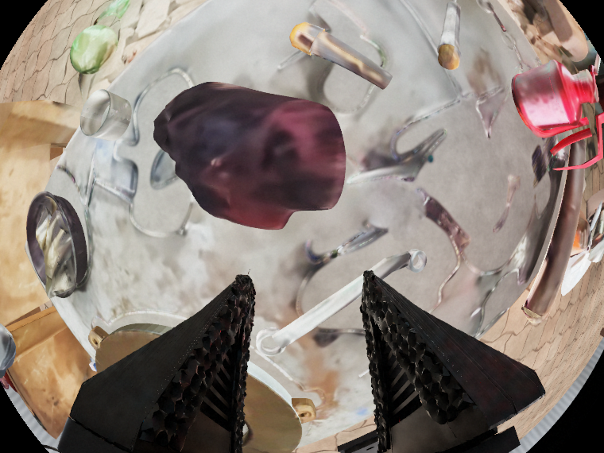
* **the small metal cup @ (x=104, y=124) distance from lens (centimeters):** 15.1
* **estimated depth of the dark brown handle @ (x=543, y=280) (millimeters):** 206
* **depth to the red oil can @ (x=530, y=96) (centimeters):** 16.0
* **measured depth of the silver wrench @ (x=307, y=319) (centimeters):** 20.3
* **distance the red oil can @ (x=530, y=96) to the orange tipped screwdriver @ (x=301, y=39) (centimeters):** 28.6
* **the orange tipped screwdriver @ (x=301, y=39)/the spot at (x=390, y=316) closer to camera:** spot at (x=390, y=316)
